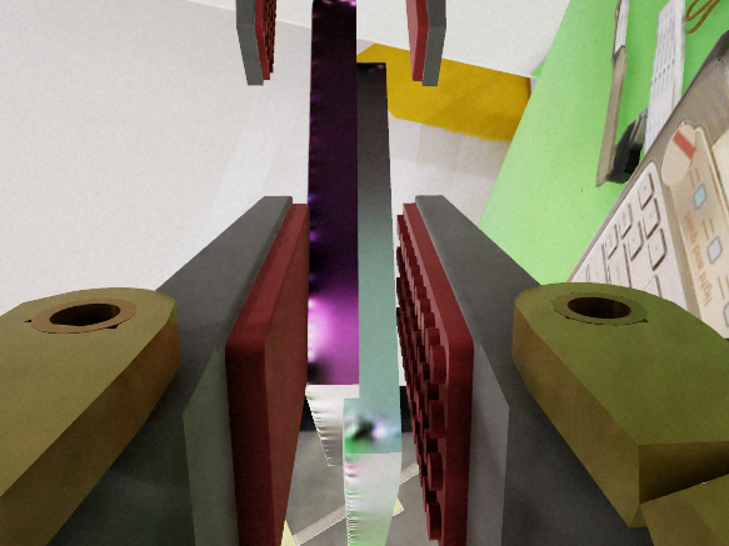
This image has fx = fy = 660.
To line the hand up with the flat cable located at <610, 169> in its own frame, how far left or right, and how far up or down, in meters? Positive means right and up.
[0.130, -0.020]
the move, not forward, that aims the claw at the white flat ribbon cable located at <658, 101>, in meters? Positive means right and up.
[0.143, 0.015]
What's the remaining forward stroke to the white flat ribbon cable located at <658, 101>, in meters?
0.214
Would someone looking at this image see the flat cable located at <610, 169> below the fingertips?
no
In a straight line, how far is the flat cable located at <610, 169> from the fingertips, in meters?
0.268
